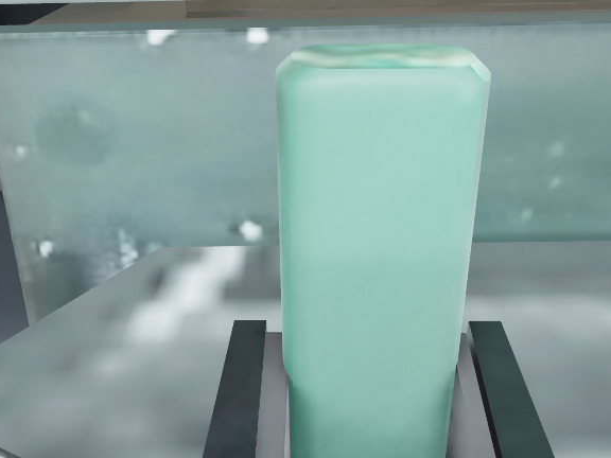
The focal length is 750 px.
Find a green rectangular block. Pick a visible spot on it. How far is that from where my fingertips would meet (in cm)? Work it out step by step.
Where the fingertips would meet: pixel (365, 369), depth ≈ 9.8 cm
Green rectangular block: pixel (345, 177), depth ≈ 7.3 cm
Forward = object depth - fingertip depth = 7.3 - 9.8 = -2.5 cm
Right of the fingertips ≈ -0.4 cm
Down from the fingertips ≈ -2.3 cm
Total distance = sqrt(forward^2 + right^2 + down^2) = sqrt((-2.5)^2 + (-0.4)^2 + (-2.3)^2) = 3.4 cm
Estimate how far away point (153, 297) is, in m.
0.23
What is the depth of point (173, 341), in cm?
20.4
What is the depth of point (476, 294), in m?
0.23
